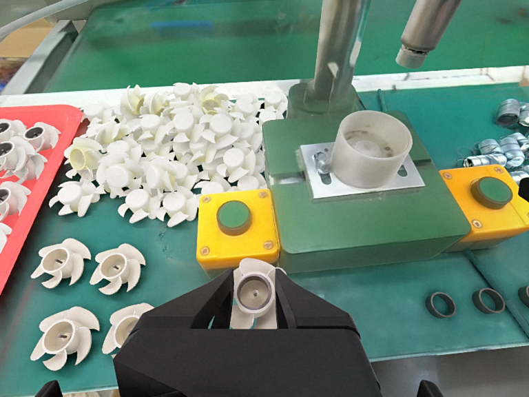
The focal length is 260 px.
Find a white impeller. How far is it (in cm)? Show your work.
Location: (63, 341)
Endpoints: (39, 325), (89, 349)
Span in pixels = sqrt((89 - 39)^2 + (349 - 325)^2) = 55 px
Actual span: about 4.6 cm
Distance = focal length * actual span / span in pixels = 260 * 4.6 / 55 = 21.7 cm
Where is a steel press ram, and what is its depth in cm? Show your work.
Location: (425, 23)
Endpoints: (408, 20), (441, 38)
Span in pixels = sqrt((441 - 408)^2 + (38 - 20)^2) = 38 px
Actual span: about 1.9 cm
Distance = focal length * actual span / span in pixels = 260 * 1.9 / 38 = 13.0 cm
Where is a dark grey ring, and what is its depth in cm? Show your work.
Location: (428, 305)
Endpoints: (429, 311), (452, 299)
Span in pixels = sqrt((452 - 429)^2 + (311 - 299)^2) = 26 px
Actual span: about 2.3 cm
Distance = focal length * actual span / span in pixels = 260 * 2.3 / 26 = 23.0 cm
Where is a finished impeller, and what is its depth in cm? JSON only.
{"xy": [12, 148], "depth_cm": 28.2}
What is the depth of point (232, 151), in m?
0.285
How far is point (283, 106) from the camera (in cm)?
36.7
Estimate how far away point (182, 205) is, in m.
0.272
